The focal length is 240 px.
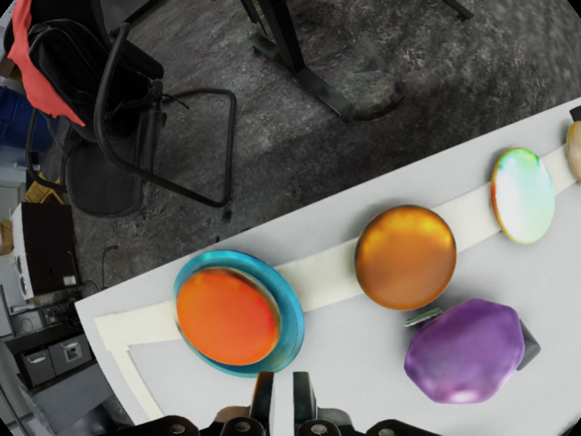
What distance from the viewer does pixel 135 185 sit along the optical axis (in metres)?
0.580

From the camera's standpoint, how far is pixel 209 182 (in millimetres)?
1037

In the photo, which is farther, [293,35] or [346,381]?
[293,35]

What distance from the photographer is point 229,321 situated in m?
0.137

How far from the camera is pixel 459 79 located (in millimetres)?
812

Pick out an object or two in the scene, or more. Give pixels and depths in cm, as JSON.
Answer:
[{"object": "dark rectangular box", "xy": [47, 232], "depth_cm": 102.9}, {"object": "black backpack", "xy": [78, 79], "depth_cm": 37.5}, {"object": "iridescent white disc", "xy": [523, 197], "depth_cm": 11.4}, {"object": "purple toy", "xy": [444, 351], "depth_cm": 9.8}, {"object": "coral red cloth", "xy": [42, 100], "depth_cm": 37.6}, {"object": "toy patty", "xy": [390, 255], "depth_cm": 12.8}]

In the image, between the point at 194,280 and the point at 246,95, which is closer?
the point at 194,280

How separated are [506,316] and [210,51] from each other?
1.478m

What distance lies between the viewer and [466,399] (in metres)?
0.079

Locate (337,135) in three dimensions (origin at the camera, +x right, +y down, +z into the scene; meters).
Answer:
(0.188, -0.334, 0.930)

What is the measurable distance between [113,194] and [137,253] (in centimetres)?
63.1

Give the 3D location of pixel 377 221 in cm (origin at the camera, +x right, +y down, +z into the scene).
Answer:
(4.9, 0.2, 13.1)

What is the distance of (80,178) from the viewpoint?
2.137ft

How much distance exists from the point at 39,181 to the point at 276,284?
3.329 ft

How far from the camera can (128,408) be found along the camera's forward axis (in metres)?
0.200

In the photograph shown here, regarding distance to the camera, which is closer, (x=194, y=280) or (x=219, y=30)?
(x=194, y=280)

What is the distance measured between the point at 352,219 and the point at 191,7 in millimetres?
1868

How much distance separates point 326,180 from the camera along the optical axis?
3.075 ft
